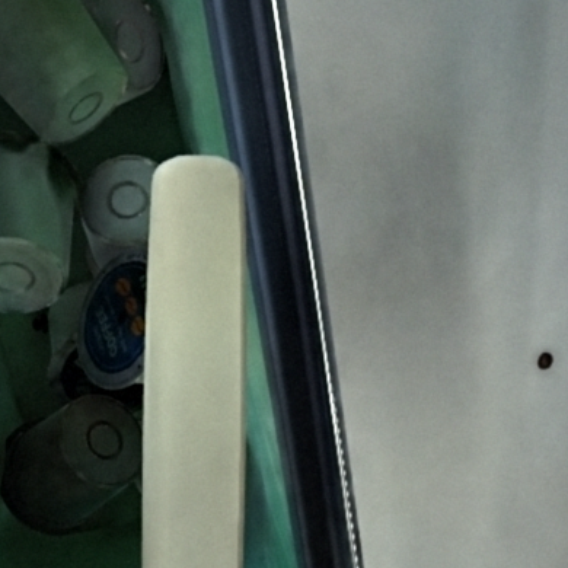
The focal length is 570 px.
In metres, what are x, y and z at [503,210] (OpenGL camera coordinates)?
(0.116, 0.036, -0.348)

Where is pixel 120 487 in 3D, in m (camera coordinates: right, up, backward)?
(-0.059, -0.073, -0.189)

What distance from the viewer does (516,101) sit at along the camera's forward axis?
342 millimetres

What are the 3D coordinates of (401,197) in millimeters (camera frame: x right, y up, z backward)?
(60, 44, -334)

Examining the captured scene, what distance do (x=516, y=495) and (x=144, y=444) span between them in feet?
1.18

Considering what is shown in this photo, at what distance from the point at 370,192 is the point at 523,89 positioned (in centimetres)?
9.3

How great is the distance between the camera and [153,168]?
217 millimetres

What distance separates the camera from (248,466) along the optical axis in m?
0.25

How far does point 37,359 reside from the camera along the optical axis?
24.5 cm

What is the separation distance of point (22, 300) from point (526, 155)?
279 millimetres

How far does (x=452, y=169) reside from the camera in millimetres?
339

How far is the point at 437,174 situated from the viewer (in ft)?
1.11

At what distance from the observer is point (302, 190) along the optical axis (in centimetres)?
10.3

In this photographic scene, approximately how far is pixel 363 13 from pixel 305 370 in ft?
0.84

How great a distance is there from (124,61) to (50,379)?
4.90 inches

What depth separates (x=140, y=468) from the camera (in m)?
0.20

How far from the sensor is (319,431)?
0.11 meters

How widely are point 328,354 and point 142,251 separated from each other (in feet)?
0.35
